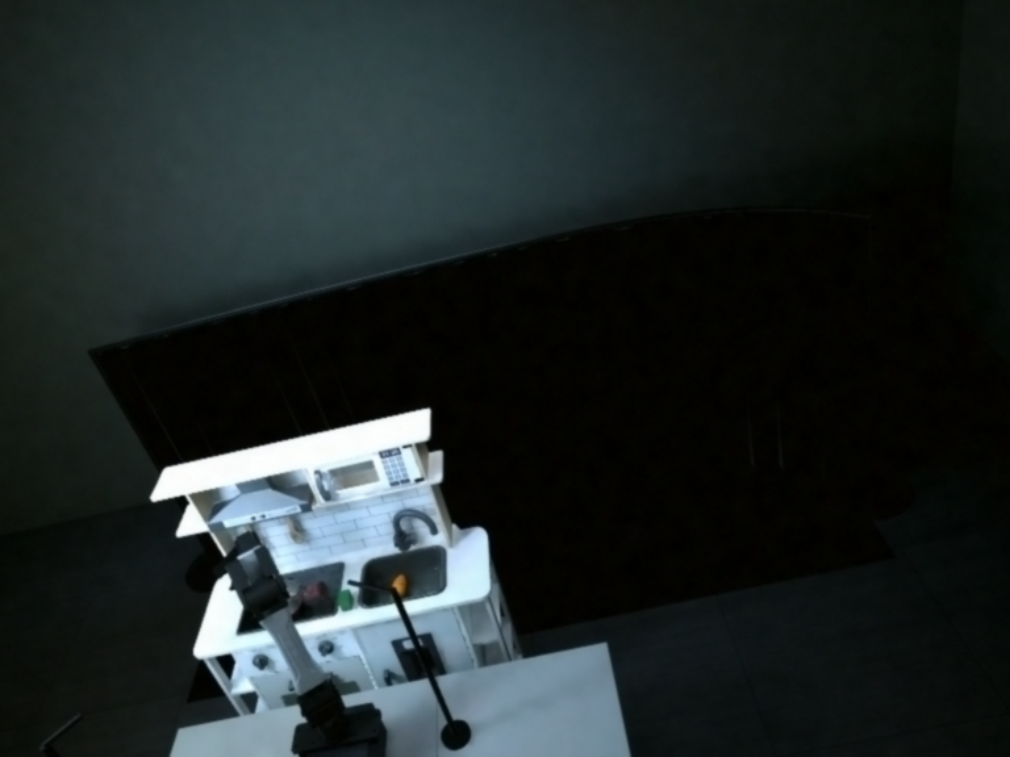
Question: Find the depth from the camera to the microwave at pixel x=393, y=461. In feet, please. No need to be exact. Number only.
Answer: 7

